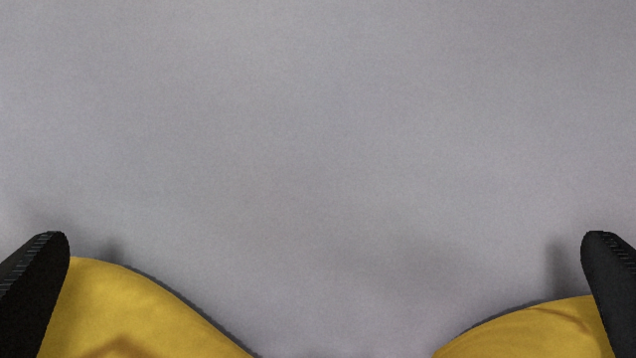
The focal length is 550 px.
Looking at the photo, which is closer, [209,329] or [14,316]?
[14,316]

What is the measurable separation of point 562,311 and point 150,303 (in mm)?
74

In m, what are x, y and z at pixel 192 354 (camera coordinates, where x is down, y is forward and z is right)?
(0.031, 0.098, -0.022)

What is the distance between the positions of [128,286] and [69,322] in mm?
11

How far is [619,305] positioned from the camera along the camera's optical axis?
79 millimetres

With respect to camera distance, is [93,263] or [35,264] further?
[93,263]

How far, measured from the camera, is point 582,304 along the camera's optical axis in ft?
0.318

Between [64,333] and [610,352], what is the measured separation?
88 mm

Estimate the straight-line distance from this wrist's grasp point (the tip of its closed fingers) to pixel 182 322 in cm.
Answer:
3.3

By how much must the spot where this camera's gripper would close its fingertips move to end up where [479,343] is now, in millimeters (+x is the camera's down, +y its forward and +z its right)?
(25, 7, 29)

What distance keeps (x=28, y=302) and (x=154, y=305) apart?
25mm

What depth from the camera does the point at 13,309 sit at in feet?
0.243

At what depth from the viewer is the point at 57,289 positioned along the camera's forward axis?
87 millimetres

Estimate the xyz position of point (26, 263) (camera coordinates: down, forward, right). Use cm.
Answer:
(1.2, 7.8, -4.2)

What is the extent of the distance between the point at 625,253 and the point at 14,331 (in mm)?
88

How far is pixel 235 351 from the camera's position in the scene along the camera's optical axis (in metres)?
0.103

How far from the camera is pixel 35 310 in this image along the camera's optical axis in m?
0.080

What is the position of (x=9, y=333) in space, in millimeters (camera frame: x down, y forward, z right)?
(21, 73, -41)

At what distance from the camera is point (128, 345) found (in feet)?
0.308

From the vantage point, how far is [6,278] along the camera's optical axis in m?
0.075

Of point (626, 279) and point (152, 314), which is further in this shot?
point (152, 314)

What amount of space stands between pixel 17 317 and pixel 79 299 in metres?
0.019

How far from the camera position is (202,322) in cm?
10.4

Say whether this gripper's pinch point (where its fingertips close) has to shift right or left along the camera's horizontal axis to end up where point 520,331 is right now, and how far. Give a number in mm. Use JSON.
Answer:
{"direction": "right", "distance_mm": 34}
